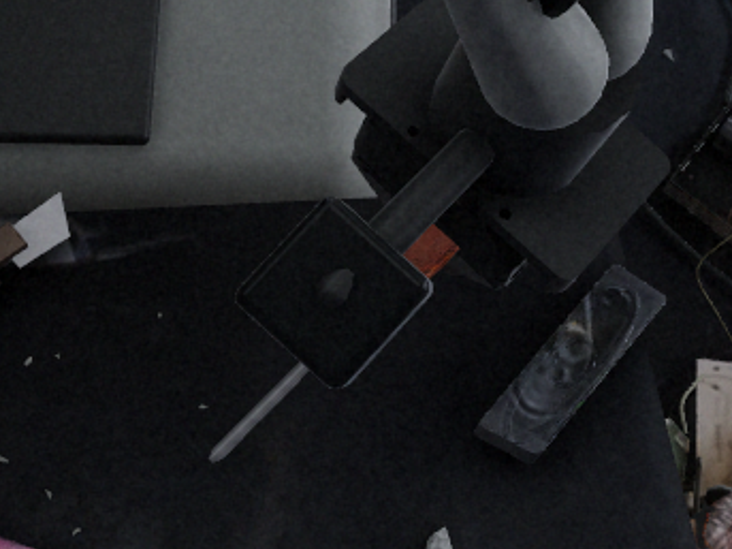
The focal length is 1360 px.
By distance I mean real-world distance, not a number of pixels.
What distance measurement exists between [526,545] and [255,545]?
0.106 meters

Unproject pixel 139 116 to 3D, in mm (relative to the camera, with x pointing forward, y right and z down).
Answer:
(817, -128, -92)

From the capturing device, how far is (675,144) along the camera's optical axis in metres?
1.047

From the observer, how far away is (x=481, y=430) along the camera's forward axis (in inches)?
21.69

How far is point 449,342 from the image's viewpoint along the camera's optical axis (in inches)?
22.89

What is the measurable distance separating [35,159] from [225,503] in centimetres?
32.8

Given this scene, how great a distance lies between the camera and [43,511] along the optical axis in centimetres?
55.9

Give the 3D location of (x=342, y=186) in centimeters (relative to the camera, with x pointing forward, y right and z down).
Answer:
(82.5, -1.3, -5.2)

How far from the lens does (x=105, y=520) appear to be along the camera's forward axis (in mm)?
558

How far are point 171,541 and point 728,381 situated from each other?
0.523m

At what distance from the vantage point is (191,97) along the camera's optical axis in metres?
0.830

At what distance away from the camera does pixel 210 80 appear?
833 mm

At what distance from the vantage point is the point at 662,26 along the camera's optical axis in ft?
3.536

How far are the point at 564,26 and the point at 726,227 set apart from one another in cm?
67.1

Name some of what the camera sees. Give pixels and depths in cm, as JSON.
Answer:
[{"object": "dark grey oblong block", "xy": [624, 310], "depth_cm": 56.2}]
